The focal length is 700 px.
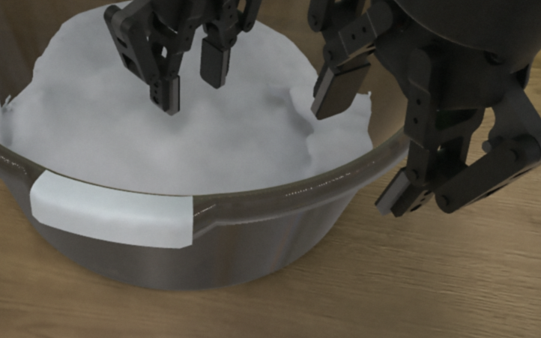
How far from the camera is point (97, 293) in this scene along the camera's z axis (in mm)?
506

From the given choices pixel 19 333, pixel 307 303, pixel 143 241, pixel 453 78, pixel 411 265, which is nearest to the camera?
pixel 453 78

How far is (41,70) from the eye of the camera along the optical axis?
1.919ft

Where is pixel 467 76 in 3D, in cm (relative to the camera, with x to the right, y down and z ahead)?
(7.4, -3.5, 27.0)

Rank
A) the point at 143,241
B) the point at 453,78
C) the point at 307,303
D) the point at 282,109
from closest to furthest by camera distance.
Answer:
the point at 453,78 < the point at 143,241 < the point at 307,303 < the point at 282,109

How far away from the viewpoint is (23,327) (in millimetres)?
481

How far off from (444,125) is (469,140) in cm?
1.9

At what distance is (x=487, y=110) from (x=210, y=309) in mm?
349

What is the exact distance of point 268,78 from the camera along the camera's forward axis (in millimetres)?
628

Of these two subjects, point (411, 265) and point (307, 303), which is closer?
point (307, 303)

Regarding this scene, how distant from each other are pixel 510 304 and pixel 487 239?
2.40 inches

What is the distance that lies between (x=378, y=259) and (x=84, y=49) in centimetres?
31.0

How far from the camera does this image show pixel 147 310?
0.50 metres

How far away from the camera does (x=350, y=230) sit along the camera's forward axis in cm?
57.2

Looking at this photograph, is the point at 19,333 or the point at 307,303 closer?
the point at 19,333

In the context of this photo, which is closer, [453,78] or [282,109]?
[453,78]

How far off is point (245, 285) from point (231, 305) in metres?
0.02

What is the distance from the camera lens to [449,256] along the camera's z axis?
566mm

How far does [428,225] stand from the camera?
0.58 metres

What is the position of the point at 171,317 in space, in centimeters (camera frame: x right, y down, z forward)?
(-7.1, 10.6, 50.0)

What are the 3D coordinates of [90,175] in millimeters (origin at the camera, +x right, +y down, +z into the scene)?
(-134, 5, 519)

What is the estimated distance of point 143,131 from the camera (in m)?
0.56

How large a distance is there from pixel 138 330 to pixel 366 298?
0.556 ft
